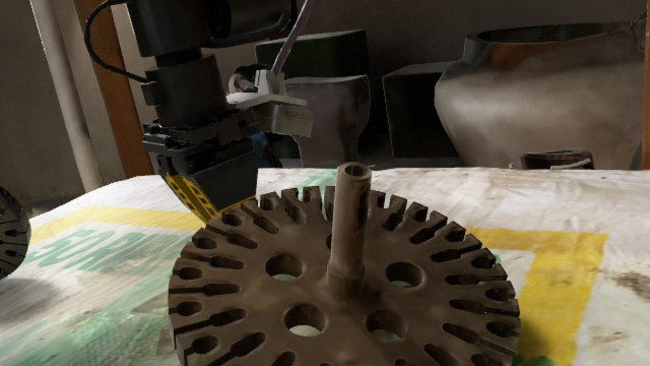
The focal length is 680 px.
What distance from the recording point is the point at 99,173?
134.2cm

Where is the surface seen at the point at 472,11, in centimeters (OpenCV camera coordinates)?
(26.1, -30.2, 121.0)

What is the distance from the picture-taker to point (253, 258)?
1.157ft

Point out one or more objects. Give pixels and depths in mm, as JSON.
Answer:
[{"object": "brown slotted disc", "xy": [236, 296], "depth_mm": 329}]

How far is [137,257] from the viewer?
0.558 m

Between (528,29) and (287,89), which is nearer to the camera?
(287,89)

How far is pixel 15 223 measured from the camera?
1.629ft

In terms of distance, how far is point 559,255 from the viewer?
0.455 meters

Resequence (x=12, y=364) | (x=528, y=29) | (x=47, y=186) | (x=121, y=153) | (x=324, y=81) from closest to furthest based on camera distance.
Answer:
(x=12, y=364), (x=324, y=81), (x=528, y=29), (x=121, y=153), (x=47, y=186)

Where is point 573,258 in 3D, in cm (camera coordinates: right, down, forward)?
(16.2, 4.9, 44.8)

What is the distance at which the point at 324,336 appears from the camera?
312 mm

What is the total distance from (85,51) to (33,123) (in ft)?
0.997

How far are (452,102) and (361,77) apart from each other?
0.139 m

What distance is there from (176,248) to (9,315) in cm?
13.8

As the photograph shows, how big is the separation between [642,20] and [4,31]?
5.169 ft

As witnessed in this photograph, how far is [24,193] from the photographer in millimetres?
1932

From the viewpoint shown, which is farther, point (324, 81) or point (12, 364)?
point (324, 81)

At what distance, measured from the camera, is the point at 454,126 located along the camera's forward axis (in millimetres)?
892
